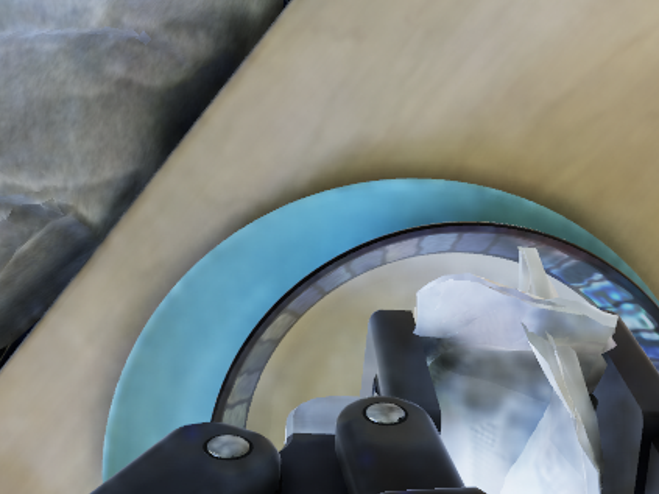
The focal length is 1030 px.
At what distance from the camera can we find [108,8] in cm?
36.3

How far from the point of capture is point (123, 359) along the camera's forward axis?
45.3cm

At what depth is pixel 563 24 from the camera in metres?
0.443

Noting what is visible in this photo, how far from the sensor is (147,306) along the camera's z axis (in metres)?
0.450

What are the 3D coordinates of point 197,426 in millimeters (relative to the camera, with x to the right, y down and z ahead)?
(-16, 21, 119)

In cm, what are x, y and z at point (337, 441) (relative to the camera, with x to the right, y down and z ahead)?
(0.1, 2.3, 12.1)

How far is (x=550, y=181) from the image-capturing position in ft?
1.486

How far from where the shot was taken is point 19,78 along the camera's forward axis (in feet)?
1.155

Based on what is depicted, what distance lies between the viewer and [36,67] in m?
0.356

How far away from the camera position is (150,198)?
44.3 cm

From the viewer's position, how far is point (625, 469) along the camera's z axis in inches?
5.43

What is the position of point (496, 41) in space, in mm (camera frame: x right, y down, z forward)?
(71, -88, 442)
